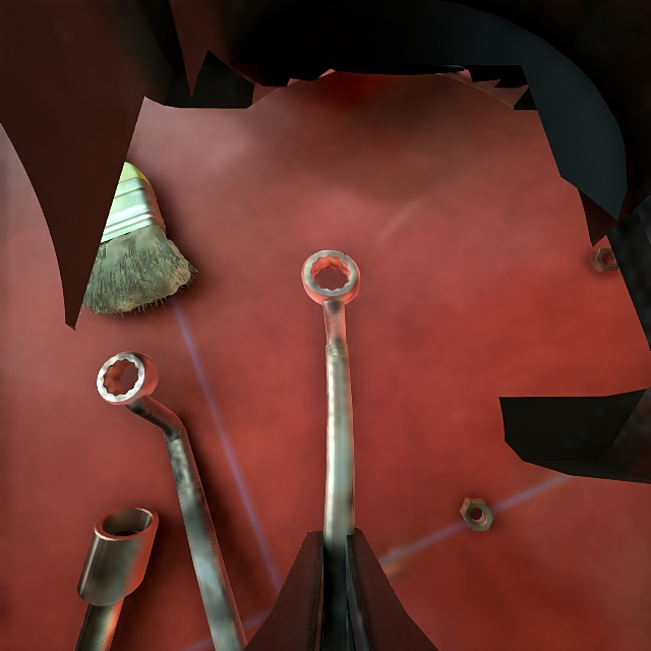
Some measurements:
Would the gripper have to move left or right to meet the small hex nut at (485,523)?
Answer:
right
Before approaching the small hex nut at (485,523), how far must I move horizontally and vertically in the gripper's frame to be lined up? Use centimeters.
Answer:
right 6.0 cm and down 1.4 cm
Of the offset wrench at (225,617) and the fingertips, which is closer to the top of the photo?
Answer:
the fingertips
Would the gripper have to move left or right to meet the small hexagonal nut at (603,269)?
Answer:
right
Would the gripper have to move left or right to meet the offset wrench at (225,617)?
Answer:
left
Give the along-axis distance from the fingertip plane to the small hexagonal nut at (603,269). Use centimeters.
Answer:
roughly 4.9 cm
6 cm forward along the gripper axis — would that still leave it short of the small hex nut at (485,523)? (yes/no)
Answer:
no
